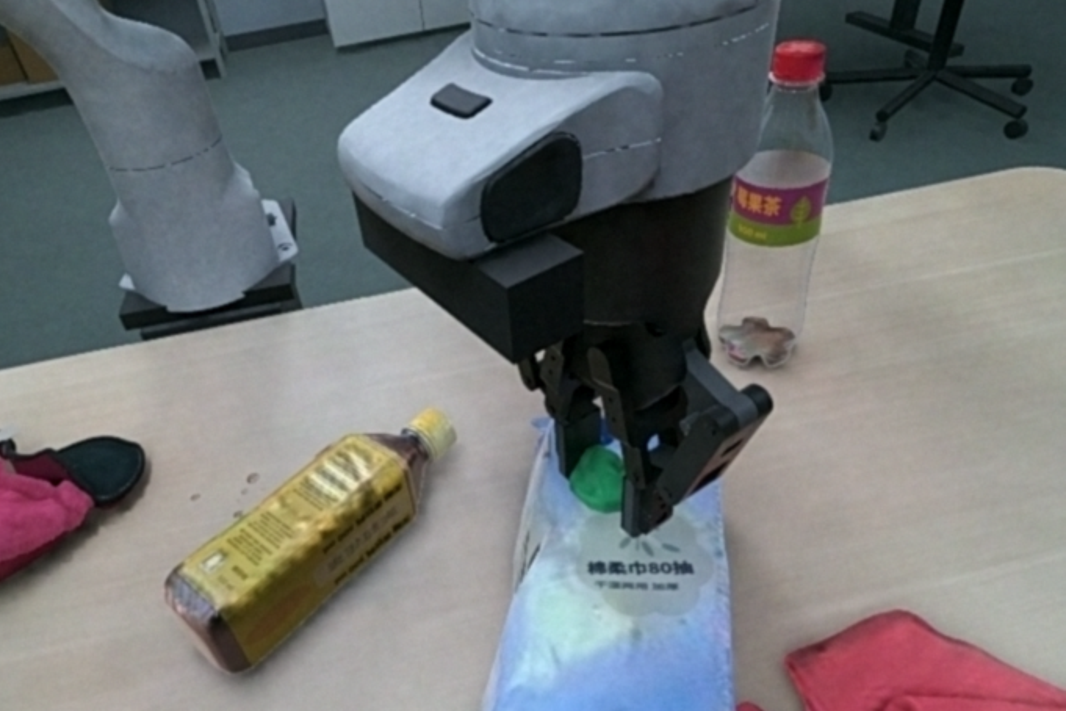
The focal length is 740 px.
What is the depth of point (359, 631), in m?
0.448
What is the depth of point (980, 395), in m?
0.540
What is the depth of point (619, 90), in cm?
18.7
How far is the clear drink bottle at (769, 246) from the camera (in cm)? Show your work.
Actual size ≈ 20.4 cm
Endpoints: (749, 359), (799, 81)
Size in the image = √((799 - 749)² + (359 - 81)²) = 282 px
Depth = focal length · actual size / size in the image = 740 · 20.4 / 282 = 53.5 cm
